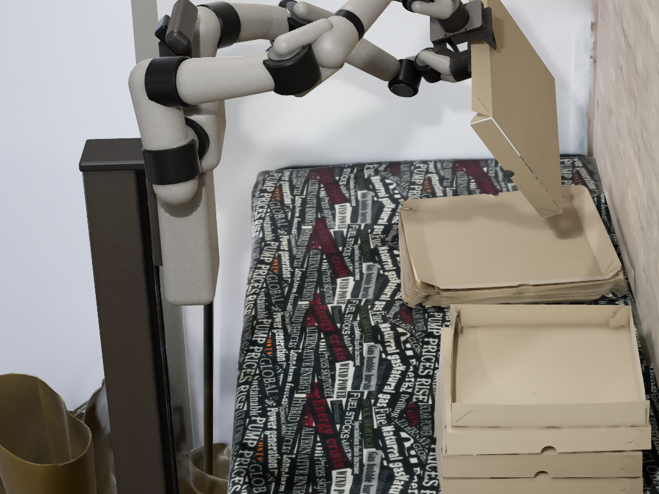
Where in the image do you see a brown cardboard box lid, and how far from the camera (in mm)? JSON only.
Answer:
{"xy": [533, 130], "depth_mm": 3519}

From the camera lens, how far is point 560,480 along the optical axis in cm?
308.0

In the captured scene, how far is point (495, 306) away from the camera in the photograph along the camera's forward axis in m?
3.31

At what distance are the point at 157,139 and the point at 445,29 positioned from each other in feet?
1.85

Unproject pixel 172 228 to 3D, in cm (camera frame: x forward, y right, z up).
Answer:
(338.8, -28.8, 3.5)

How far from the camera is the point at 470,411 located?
303.2 cm

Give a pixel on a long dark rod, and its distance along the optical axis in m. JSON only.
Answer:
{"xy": [204, 475], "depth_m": 4.467}

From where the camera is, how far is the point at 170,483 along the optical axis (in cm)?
370.4

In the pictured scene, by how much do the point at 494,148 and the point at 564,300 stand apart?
41.3cm

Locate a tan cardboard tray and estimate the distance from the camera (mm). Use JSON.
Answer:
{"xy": [556, 255], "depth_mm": 3765}

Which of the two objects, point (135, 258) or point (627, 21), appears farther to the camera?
point (627, 21)

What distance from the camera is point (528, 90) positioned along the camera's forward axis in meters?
3.56

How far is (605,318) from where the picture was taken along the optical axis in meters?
3.31

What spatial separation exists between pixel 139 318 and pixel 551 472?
889 millimetres

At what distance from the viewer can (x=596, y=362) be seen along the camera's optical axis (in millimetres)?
3207

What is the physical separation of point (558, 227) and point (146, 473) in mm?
996

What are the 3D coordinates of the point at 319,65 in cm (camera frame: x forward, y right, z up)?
(312.4, -1.7, 30.7)

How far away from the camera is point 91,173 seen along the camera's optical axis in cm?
337.6

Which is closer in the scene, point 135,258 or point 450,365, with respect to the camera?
point 450,365

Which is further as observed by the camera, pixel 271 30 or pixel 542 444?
pixel 271 30
